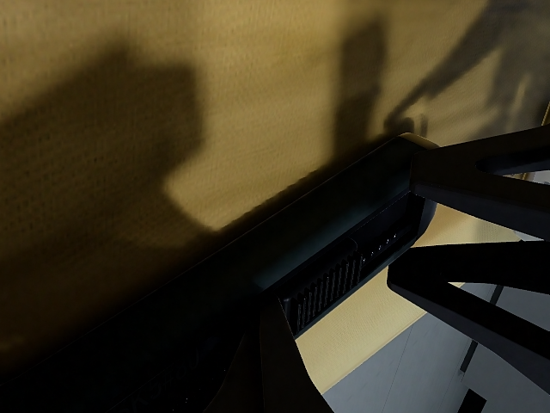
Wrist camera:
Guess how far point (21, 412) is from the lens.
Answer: Close to 93 mm.
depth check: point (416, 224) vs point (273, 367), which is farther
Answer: Point (416, 224) lies farther out.
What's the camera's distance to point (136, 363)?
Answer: Somewhere near 102 mm.
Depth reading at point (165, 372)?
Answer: Close to 116 mm.
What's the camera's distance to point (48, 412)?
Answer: It's 94 mm away.
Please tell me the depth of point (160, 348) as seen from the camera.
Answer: 105 mm or so.
